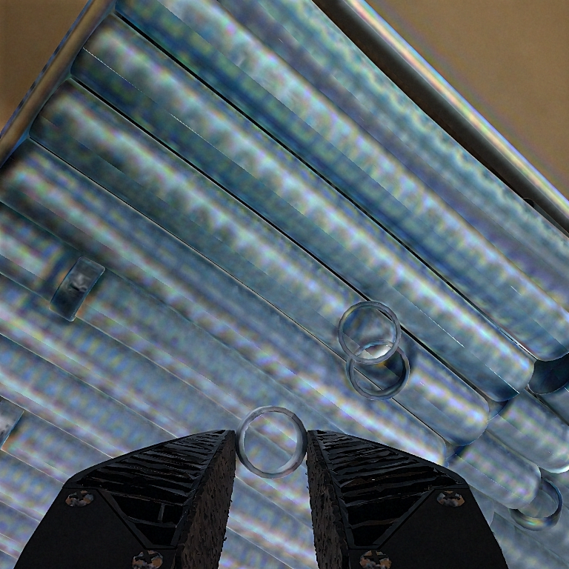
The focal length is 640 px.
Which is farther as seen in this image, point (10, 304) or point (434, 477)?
point (10, 304)

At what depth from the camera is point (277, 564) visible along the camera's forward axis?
22.9 centimetres

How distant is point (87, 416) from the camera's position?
195mm

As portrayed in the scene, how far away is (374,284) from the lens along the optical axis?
179 millimetres

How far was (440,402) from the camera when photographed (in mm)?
195

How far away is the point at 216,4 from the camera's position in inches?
5.97

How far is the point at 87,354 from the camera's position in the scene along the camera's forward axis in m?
0.187

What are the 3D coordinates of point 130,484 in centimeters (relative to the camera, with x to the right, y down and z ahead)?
(-2.9, 3.8, 12.1)

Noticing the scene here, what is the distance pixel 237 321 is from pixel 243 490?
0.065 m

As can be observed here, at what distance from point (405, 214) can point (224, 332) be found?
6.1 centimetres

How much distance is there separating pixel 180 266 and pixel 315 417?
0.214ft

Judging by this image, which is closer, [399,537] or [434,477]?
[399,537]

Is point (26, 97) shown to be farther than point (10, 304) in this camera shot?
No

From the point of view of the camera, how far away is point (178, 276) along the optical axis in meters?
0.177

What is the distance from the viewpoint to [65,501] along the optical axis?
0.114 metres

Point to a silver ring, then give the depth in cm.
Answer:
(301, 437), 16.4 cm

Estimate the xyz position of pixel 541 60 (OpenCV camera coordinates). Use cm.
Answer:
(5.6, -4.9, 14.1)

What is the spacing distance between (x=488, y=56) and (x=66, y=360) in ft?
0.453
